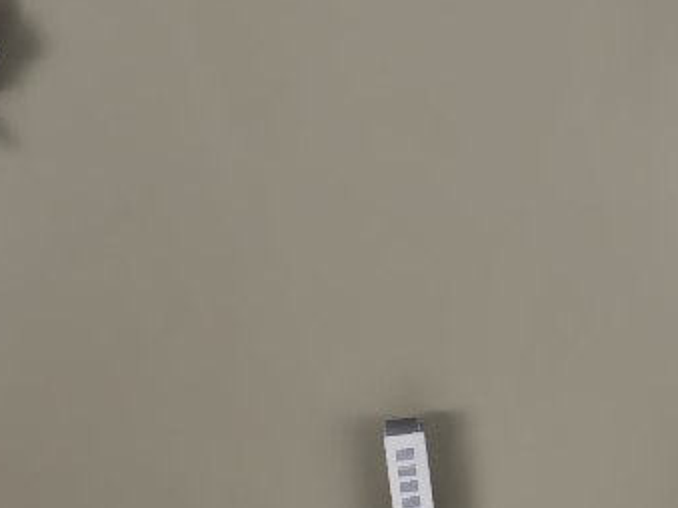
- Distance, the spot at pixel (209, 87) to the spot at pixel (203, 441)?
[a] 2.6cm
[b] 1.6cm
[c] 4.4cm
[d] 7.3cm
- c
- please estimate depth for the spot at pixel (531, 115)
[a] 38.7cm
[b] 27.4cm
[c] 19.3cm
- c
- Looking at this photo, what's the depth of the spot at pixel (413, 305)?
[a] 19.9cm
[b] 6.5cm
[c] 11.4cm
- a
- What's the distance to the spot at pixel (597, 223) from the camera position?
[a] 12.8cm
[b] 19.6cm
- b
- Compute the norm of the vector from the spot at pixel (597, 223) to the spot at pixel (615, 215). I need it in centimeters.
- 0.2cm
